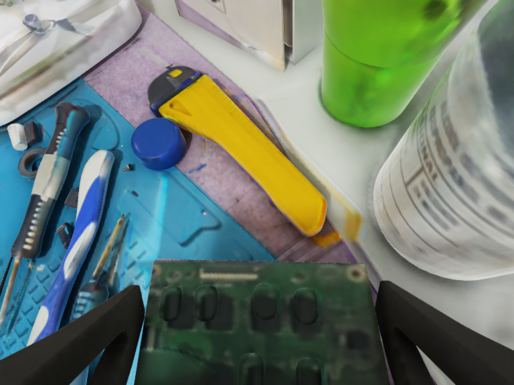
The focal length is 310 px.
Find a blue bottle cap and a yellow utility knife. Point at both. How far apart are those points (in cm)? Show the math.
Blue bottle cap: pixel (150, 148), depth: about 18.3 cm
Yellow utility knife: pixel (237, 132), depth: about 18.3 cm
Gap across the image: about 5.2 cm
Depth gap = 18.3 - 18.3 = 0.0 cm
Straight-line distance = sqrt(gap across the image^2 + depth gap^2) = sqrt(5.2^2 + 0.0^2) = 5.2 cm
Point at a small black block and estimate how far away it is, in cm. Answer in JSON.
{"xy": [30, 130], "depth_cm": 20.9}
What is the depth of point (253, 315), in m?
0.105
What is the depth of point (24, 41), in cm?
21.3
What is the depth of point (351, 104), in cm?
17.8
